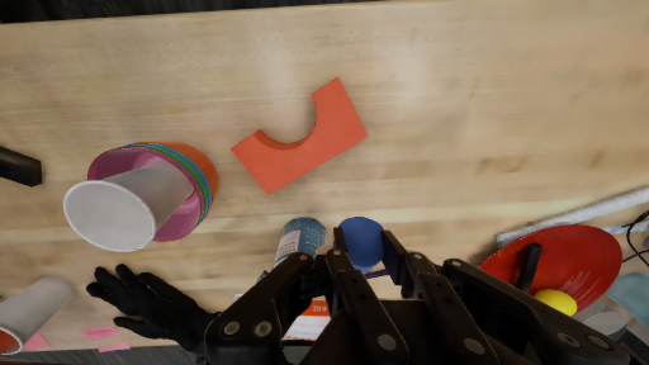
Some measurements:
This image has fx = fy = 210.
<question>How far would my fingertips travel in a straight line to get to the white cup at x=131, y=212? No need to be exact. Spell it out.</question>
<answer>Twenty-seven centimetres</answer>
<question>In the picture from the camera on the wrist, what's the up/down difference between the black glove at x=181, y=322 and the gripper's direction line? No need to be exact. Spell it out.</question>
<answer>Twenty-seven centimetres down</answer>
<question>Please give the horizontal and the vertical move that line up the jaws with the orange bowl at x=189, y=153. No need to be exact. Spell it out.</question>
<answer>Nineteen centimetres left, six centimetres up</answer>
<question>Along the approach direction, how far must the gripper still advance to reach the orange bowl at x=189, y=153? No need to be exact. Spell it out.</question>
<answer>Ten centimetres</answer>
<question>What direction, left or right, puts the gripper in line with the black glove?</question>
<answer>Left</answer>
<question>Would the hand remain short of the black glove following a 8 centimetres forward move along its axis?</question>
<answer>Yep</answer>
